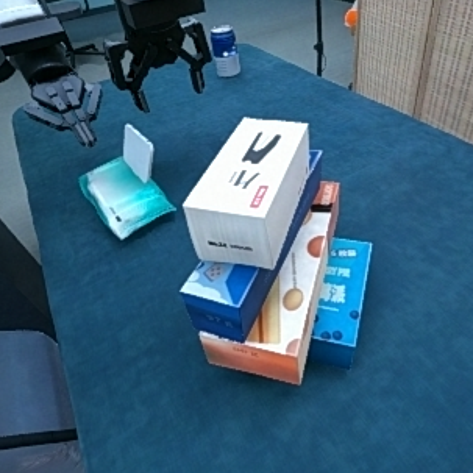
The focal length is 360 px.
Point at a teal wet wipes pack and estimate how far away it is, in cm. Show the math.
Location: (136, 192)
Edges: (90, 201), (151, 166)
Span in the image = √((151 − 90)² + (201 − 166)²) = 70 px
Physical span ≈ 11.4 cm
Distance = focal length × physical span / span in the image = 360 × 11.4 / 70 = 58.6 cm
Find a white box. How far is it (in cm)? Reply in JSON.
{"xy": [263, 195], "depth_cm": 25.2}
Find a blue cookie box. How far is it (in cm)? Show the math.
Location: (350, 283)
Edges: (328, 364), (353, 240)
Span in the image = √((353 − 328)² + (364 − 240)²) = 126 px
Physical span ≈ 14.3 cm
Distance = focal length × physical span / span in the image = 360 × 14.3 / 126 = 40.9 cm
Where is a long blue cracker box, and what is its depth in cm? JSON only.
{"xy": [219, 298], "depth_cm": 25.9}
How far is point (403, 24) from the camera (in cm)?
134.9
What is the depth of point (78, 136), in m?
0.590
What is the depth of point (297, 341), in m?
0.287
